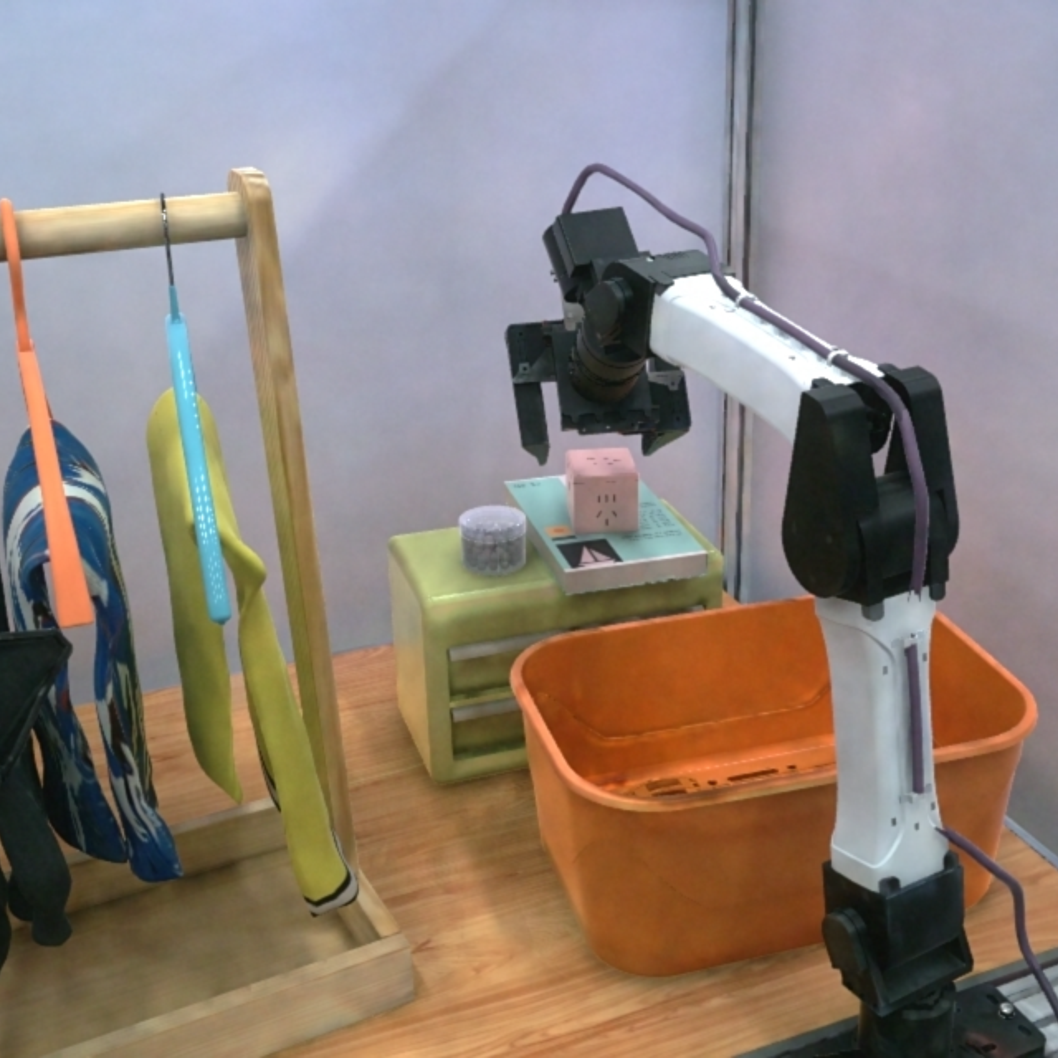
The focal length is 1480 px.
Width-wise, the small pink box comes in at 67 mm.
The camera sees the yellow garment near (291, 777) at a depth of 955 mm.
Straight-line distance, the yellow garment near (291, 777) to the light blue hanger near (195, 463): 241 mm.
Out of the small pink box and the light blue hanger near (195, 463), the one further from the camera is the small pink box.
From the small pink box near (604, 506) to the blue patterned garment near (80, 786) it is 545 mm.
